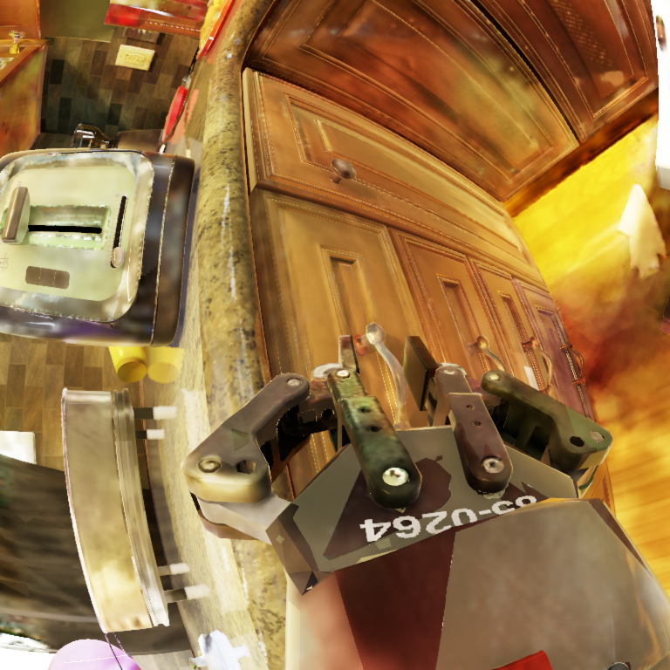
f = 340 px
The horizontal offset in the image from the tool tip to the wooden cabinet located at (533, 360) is 297 mm right.
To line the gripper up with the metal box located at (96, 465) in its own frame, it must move 190 mm down.
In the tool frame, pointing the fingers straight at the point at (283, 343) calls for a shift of 54 mm left and 15 mm down.
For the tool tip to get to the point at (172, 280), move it 135 mm left, 27 mm up and 68 mm forward.
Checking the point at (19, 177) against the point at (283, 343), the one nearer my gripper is the point at (283, 343).
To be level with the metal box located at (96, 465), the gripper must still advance 87 mm.
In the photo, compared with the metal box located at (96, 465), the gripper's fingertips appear higher.
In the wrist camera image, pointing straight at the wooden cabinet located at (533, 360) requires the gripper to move down.
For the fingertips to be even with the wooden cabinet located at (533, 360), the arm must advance 239 mm.
